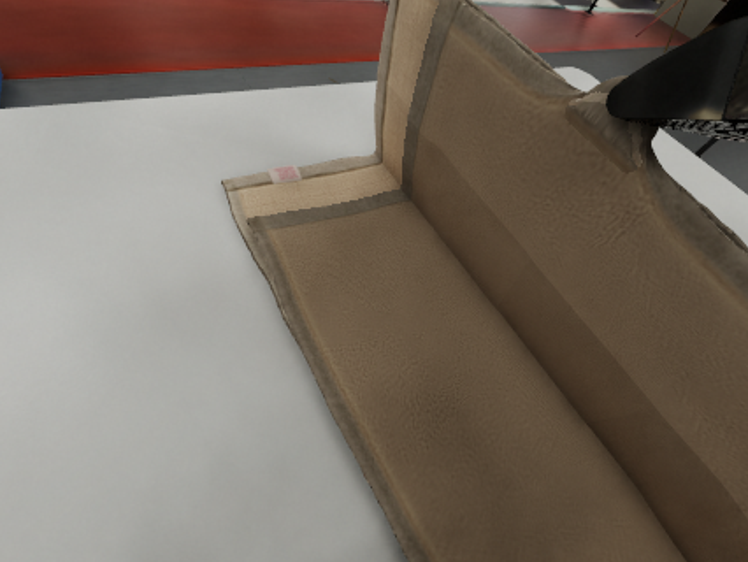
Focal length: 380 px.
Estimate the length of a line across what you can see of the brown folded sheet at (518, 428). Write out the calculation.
Physical span ≈ 21.6 cm
Opposite edges: (398, 540), (734, 231)
Span in the image = √((734 - 398)² + (540 - 231)²) = 456 px
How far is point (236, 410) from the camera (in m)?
0.235
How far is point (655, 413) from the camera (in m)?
0.202
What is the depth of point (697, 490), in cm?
20.3
